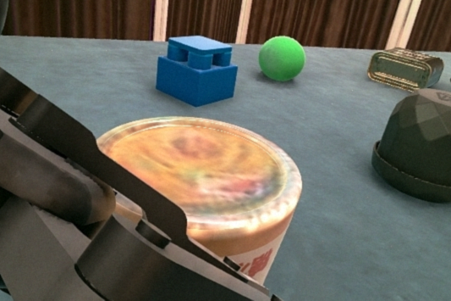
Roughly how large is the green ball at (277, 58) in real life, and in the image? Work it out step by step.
Physical size ~ 6.4 cm
Edges: (258, 58), (305, 58)
Size in pixels = 305 - 258 = 47 px
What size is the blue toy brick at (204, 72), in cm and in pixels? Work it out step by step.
Physical size ~ 8.8 cm
Edges: (157, 65), (236, 77)
Size in pixels = sqrt((236 - 157)**2 + (77 - 65)**2) = 80 px
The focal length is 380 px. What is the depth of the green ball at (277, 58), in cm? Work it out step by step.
Distance = focal length * physical size / size in pixels = 380 * 6.4 / 47 = 51.7 cm
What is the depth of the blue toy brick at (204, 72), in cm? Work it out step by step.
Distance = focal length * physical size / size in pixels = 380 * 8.8 / 80 = 41.8 cm
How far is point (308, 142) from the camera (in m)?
0.354
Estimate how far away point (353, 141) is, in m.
0.374
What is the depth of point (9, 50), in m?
0.479
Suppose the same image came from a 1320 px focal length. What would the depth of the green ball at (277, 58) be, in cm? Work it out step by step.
Distance = focal length * physical size / size in pixels = 1320 * 6.4 / 47 = 179.7 cm
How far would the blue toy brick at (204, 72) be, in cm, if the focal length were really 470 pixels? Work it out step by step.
Distance = focal length * physical size / size in pixels = 470 * 8.8 / 80 = 51.7 cm
